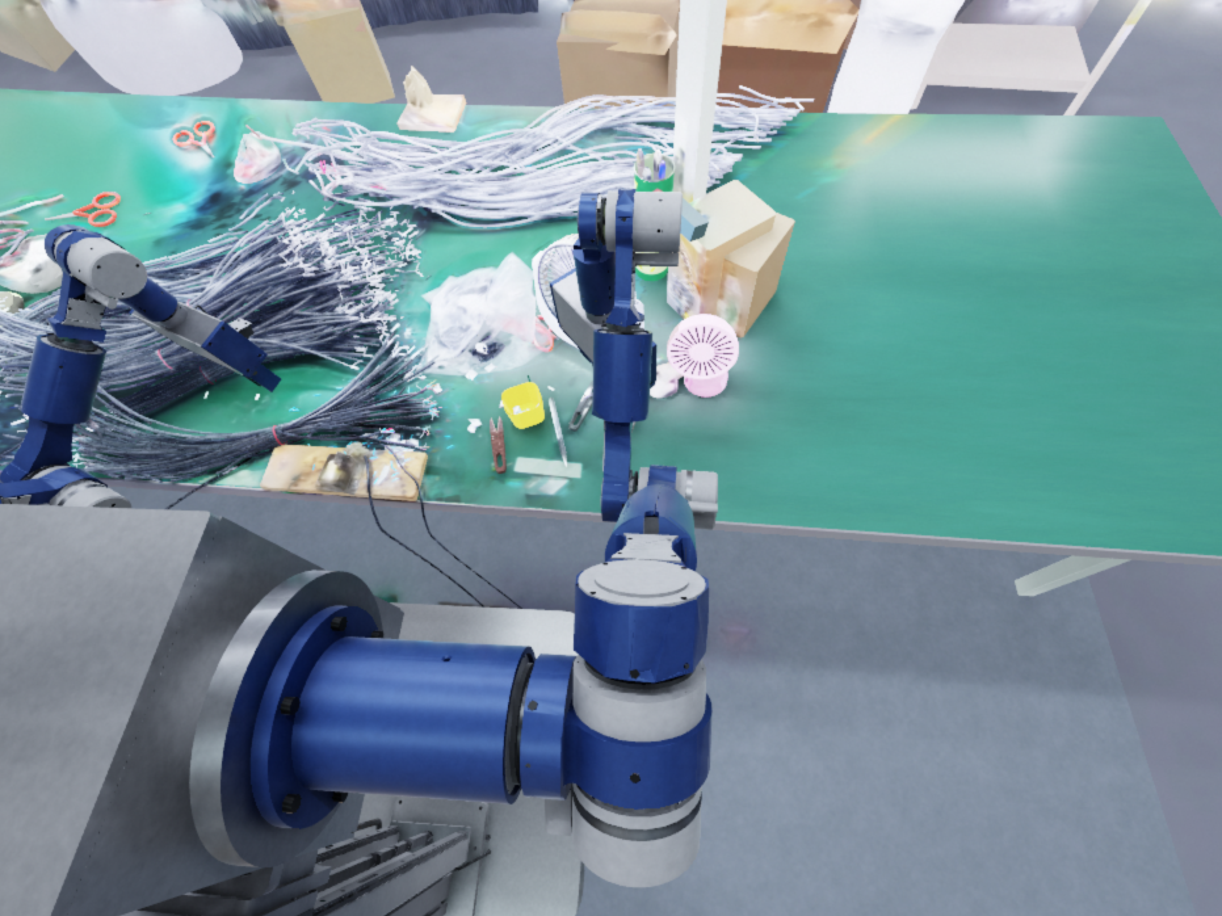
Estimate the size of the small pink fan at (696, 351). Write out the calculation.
Physical span ≈ 10.9 cm
Opposite edges: (669, 340), (732, 366)
Span in pixels = √((732 - 669)² + (366 - 340)²) = 68 px
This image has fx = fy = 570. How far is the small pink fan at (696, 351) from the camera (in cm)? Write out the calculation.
Depth = focal length × physical span / span in pixels = 570 × 10.9 / 68 = 91.4 cm
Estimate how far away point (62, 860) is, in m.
0.233
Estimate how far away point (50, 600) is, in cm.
28.3
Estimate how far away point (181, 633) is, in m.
0.284
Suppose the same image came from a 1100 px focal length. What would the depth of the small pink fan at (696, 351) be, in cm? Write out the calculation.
Depth = focal length × physical span / span in pixels = 1100 × 10.9 / 68 = 176.3 cm
